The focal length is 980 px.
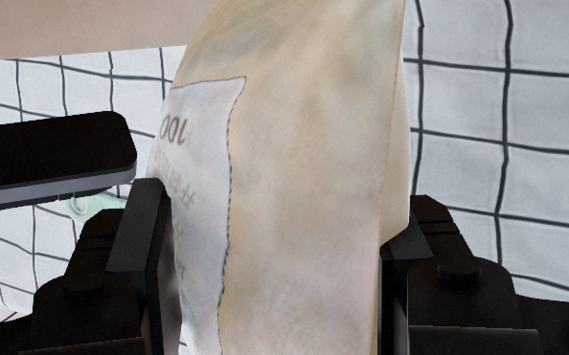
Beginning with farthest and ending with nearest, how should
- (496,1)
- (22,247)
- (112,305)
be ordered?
(22,247), (496,1), (112,305)

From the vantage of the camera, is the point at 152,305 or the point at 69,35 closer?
the point at 152,305

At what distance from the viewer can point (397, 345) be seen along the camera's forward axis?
0.125 meters

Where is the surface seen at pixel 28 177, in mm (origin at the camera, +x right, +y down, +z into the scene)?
(-65, 0, 245)

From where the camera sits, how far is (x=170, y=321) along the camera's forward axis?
136 millimetres

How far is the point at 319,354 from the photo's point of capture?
0.126m

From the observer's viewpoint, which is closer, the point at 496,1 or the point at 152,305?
the point at 152,305

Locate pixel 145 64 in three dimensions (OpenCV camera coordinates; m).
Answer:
(-0.092, -0.075, 0.645)

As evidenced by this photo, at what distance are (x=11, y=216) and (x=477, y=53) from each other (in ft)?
1.404

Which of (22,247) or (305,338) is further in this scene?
(22,247)

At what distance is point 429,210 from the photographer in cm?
14.8

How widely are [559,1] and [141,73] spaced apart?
286 millimetres

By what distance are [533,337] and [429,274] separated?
0.99 inches

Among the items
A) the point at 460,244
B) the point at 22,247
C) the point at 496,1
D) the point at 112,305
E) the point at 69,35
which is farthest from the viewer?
the point at 22,247

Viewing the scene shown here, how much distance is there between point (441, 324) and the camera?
0.106 metres

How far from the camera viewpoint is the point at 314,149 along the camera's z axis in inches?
4.75

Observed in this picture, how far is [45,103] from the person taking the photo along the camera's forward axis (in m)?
0.713

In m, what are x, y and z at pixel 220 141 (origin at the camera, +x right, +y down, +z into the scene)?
(-0.009, -0.005, 0.132)

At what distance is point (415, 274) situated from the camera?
0.117 metres

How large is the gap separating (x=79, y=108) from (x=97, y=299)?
59.7cm

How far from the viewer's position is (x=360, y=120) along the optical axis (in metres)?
0.115
